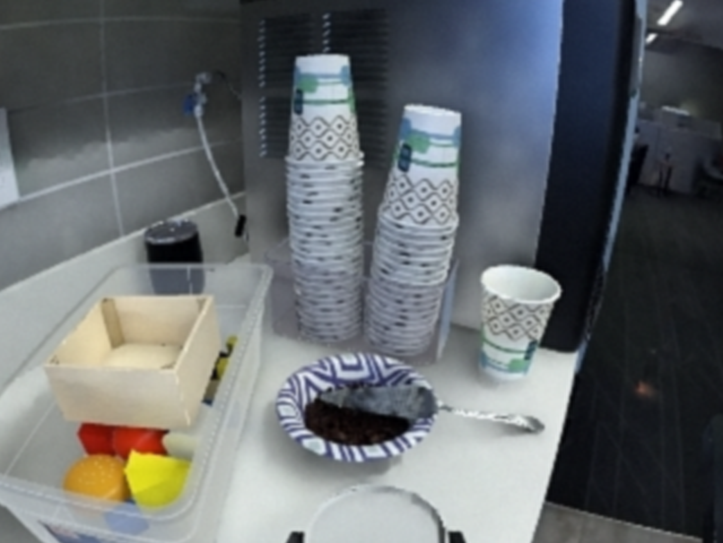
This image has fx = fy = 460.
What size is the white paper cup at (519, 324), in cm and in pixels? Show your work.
Real size ≈ 13.1 cm
Edges: (519, 267), (519, 381)
Size in the image = 381 − 267 = 114 px
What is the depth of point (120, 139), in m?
0.543
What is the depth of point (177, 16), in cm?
56.0
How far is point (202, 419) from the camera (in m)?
0.365
